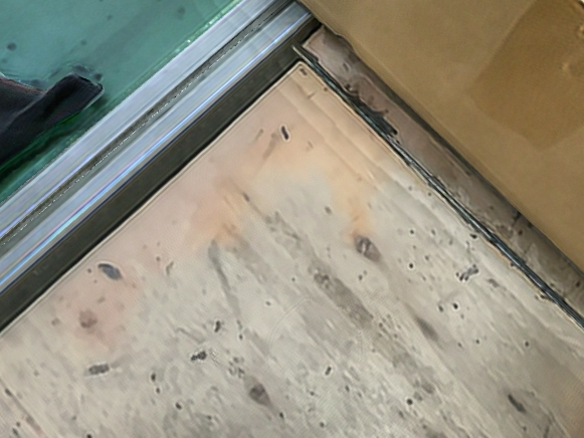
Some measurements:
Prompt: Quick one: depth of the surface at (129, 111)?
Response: ~346 mm

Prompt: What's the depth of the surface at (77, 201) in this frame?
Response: ~333 mm

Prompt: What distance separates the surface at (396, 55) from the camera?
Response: ~303 mm

